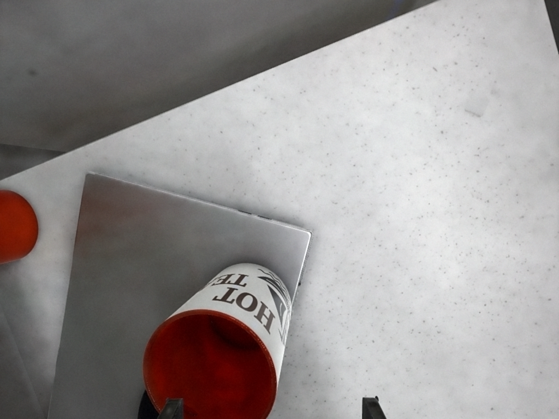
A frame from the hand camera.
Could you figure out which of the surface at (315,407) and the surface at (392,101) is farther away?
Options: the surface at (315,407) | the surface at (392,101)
the surface at (315,407)

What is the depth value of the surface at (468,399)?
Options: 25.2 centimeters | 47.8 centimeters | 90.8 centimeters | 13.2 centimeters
25.2 centimeters

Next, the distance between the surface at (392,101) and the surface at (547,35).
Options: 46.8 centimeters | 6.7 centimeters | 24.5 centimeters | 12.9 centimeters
12.9 centimeters

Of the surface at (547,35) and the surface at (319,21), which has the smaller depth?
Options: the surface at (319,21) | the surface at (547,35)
the surface at (547,35)

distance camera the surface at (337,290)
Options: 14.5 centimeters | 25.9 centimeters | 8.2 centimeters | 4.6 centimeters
25.9 centimeters

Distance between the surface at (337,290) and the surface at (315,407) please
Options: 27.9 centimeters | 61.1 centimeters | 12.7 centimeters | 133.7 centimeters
12.7 centimeters

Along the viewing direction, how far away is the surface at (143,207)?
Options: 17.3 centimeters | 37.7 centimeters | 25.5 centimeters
25.5 centimeters

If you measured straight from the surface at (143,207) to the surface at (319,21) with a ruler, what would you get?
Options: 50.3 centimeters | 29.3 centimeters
29.3 centimeters

